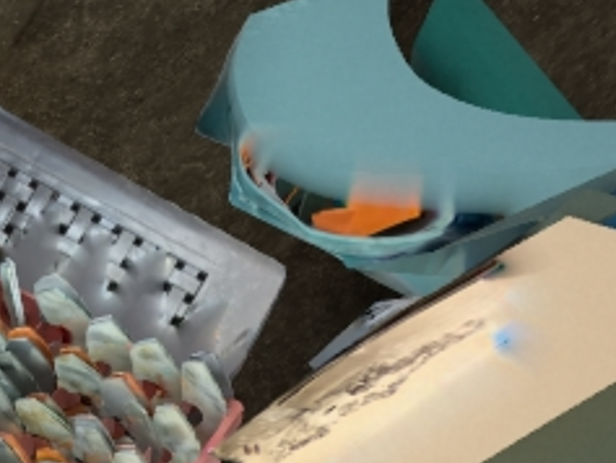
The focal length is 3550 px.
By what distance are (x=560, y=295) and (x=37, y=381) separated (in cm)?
67.9

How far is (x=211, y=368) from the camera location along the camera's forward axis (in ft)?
14.79

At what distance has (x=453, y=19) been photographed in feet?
16.51

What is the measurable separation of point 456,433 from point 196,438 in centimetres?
33.4

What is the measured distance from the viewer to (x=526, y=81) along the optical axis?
5012mm

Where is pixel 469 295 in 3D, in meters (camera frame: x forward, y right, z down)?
(4.500, 0.204, 0.081)

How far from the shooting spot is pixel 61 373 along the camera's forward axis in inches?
178.12

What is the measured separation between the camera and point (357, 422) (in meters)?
4.41

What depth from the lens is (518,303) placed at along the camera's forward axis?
449.8cm

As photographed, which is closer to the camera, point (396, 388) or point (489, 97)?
point (396, 388)

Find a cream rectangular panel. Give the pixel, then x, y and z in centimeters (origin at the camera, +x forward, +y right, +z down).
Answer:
(440,378), at (444.1, 16.6, 18.4)

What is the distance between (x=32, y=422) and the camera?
449.7 cm

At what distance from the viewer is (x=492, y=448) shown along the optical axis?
4402mm

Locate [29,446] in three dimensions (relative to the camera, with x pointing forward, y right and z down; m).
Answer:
(4.569, -0.357, 0.276)

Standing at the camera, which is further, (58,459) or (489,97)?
(489,97)

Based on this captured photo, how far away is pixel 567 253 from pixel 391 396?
311 mm

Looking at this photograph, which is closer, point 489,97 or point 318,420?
point 318,420

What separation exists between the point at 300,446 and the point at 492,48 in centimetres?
86.5
